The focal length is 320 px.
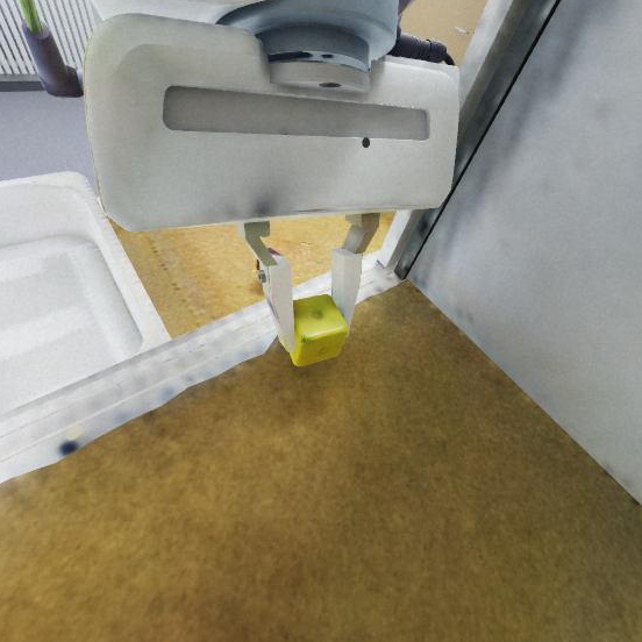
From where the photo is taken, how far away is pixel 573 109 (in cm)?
18.0

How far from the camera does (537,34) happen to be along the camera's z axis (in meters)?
0.175

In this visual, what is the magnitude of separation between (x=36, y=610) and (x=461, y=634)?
219mm

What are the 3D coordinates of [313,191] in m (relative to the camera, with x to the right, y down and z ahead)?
(-0.003, -0.069, 0.169)

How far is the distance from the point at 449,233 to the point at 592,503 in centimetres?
23.9

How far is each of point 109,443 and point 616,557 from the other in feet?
1.146

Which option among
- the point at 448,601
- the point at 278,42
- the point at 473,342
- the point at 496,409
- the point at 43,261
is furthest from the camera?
the point at 43,261

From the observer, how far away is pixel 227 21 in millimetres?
126

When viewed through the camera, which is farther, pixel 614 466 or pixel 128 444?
pixel 614 466

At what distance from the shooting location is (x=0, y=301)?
1.643 feet

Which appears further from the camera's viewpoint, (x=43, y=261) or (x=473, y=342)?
(x=43, y=261)

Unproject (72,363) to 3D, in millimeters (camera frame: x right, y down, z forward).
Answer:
(-341, 57, 468)

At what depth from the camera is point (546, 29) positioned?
17.5cm

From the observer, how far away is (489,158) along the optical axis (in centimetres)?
23.0

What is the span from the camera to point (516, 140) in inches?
8.29

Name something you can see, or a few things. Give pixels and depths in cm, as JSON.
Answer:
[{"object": "yellow block", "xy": [319, 312], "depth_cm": 22.1}]

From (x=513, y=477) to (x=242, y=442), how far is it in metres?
0.202

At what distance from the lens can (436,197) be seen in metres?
0.205
